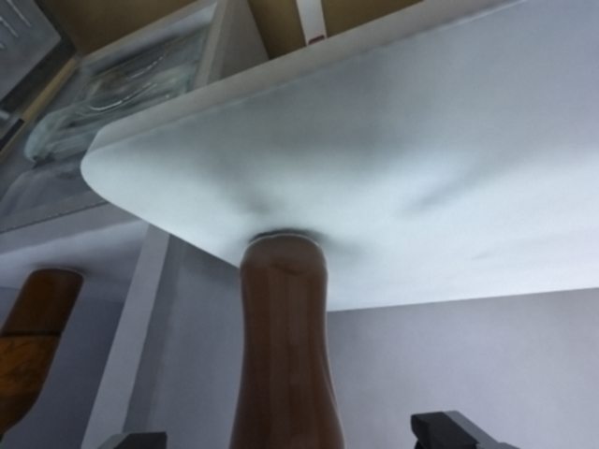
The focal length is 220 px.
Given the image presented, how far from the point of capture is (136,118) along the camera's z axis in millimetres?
84

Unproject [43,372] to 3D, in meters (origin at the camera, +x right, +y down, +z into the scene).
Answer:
(-0.329, 0.191, 0.278)

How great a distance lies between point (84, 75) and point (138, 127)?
0.84 meters

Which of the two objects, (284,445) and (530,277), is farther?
(530,277)

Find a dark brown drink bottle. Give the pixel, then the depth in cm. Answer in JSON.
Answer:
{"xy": [299, 406], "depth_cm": 10.3}

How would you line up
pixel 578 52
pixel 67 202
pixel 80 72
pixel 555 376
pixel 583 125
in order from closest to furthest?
1. pixel 578 52
2. pixel 583 125
3. pixel 67 202
4. pixel 555 376
5. pixel 80 72

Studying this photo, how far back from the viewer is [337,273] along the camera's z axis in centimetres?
25.5

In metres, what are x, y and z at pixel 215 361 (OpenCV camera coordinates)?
(-0.076, 0.125, 0.197)

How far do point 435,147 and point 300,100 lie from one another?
0.06m

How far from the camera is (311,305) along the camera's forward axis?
0.13 metres

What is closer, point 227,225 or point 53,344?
point 227,225

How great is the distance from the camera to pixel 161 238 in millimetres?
201

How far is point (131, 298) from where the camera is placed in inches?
7.05

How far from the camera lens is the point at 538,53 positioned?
0.200ft

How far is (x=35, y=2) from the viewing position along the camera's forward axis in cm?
49.6

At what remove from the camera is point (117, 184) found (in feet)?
0.33

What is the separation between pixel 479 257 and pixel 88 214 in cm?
44.2

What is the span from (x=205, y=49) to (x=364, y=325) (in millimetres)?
697
